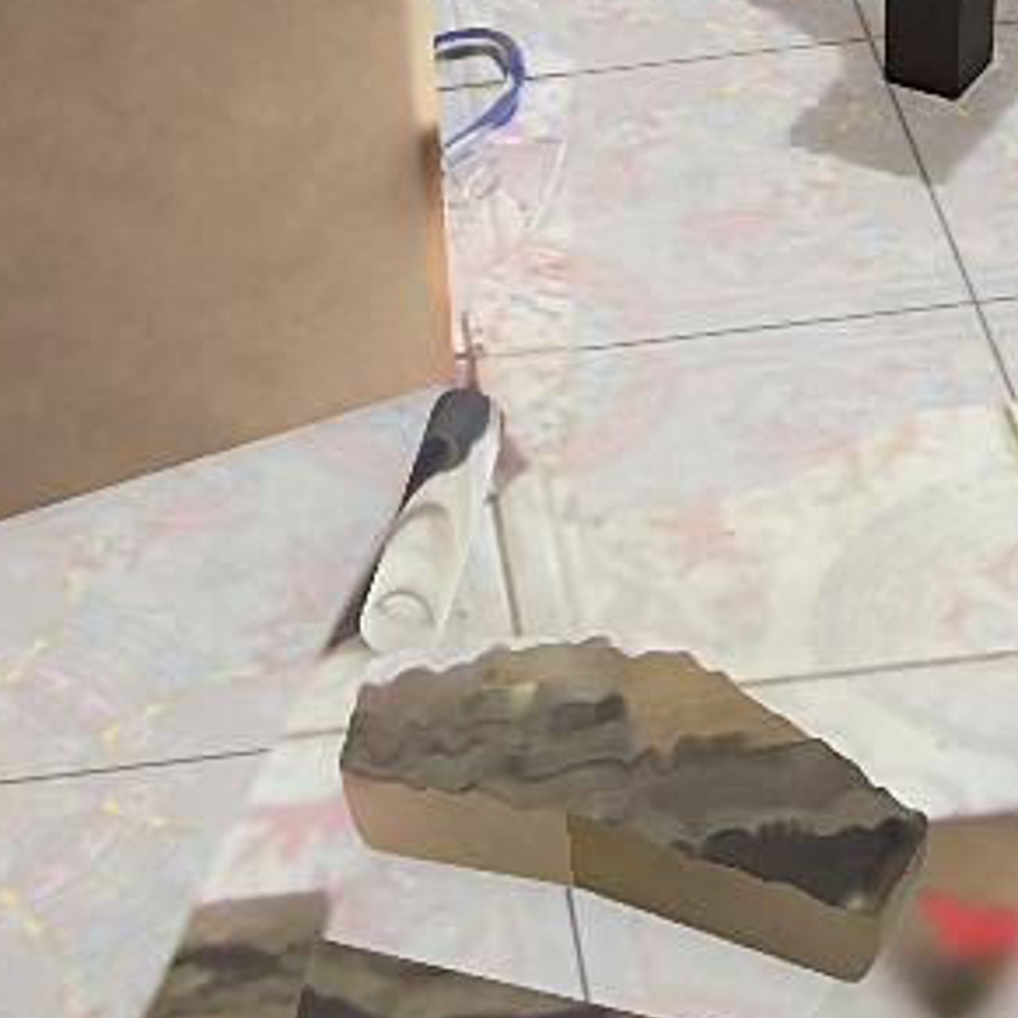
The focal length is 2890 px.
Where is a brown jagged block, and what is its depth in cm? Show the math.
Pixel: (638, 802)
Endpoints: (357, 698), (925, 856)
Span in the image = √((925 − 357)² + (856 − 698)²) = 590 px
Real span ≈ 28.2 cm
Distance = focal length × real span / span in the image = 2890 × 28.2 / 590 = 138.1 cm
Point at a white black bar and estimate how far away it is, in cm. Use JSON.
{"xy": [411, 592], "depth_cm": 148.0}
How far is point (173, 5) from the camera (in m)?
1.448
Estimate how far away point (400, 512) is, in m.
1.538
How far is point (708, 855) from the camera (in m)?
1.306
